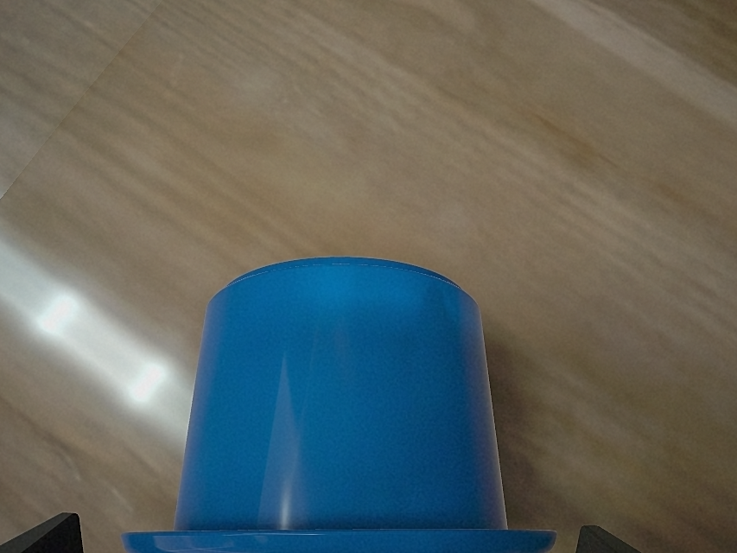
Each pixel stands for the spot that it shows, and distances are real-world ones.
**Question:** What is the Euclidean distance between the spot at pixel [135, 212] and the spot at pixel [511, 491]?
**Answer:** about 4.9 inches

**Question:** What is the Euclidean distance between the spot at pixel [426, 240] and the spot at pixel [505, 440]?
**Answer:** about 2.2 inches

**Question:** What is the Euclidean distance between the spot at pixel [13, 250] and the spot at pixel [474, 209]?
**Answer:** about 5.0 inches

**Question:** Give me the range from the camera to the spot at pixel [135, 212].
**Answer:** about 6.3 inches

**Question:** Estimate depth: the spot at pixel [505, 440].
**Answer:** about 6.0 inches

